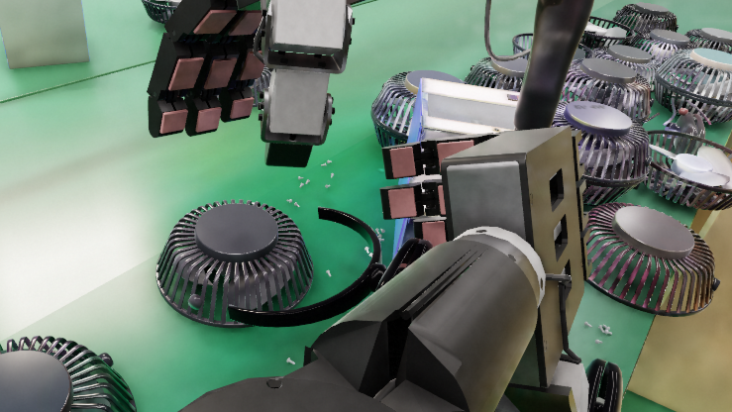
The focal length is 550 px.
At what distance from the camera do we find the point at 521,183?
0.791ft

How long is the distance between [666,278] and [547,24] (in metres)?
0.28

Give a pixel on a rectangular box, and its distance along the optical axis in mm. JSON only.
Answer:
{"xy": [42, 28], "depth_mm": 774}

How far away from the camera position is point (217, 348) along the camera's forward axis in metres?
0.44

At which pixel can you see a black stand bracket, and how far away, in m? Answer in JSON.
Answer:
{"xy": [264, 319], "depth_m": 0.414}

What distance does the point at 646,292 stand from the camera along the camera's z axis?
0.58 m

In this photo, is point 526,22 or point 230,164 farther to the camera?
point 526,22

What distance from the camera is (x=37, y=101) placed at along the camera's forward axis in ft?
2.35

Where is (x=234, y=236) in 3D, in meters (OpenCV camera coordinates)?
(-0.116, 0.026, 0.477)

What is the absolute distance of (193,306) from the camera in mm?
452

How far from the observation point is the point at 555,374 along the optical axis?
28.9 centimetres

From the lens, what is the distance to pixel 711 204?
2.286 feet

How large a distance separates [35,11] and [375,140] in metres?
0.53

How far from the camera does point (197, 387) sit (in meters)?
0.41

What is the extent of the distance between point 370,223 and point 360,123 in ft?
0.77

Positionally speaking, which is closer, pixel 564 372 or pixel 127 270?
pixel 564 372

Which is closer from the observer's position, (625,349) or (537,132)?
(537,132)

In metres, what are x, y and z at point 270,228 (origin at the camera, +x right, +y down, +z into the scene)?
(-0.086, 0.020, 0.494)

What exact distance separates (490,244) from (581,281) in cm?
16.1
